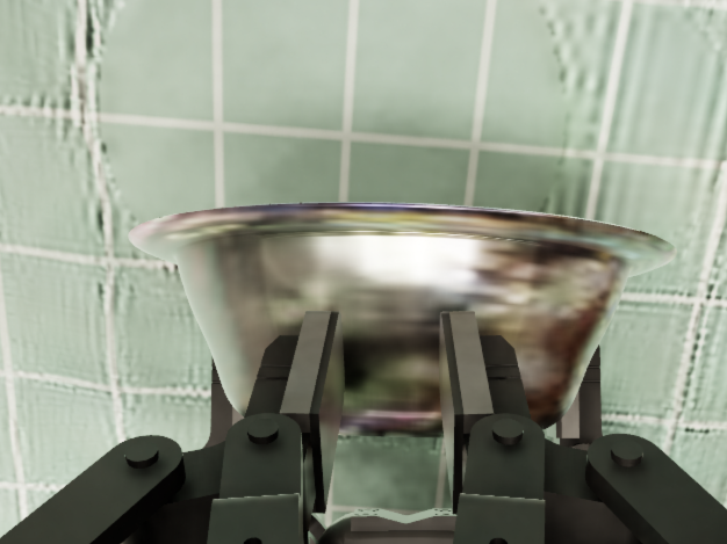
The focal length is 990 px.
**Would the gripper have to move left or right to meet pixel (451, 161)?
A: right
B: left**
A: right

**If I want the fingers aimed exactly at pixel (100, 70), how do I shift them without going forward?
A: 0.089 m left, then 0.024 m up
B: 0.089 m right, then 0.024 m up
C: 0.089 m left, then 0.024 m down
D: 0.089 m right, then 0.024 m down**
A: 0.089 m left, then 0.024 m up

**what's the in-plane offset to pixel (688, 72) from the tool tip's line
A: 0.084 m right, then 0.023 m up
B: 0.084 m right, then 0.023 m down
C: 0.084 m left, then 0.023 m down
D: 0.084 m left, then 0.023 m up**
A: 0.084 m right, then 0.023 m up

**What's the distance to pixel (688, 72) from the camera position?
A: 0.103 m
B: 0.173 m
C: 0.291 m**
C: 0.291 m

**Report the distance pixel (451, 161) lies ahead of the fingertips along the gripper's heading.
A: 0.015 m
B: 0.120 m
C: 0.030 m
D: 0.060 m**
B: 0.120 m

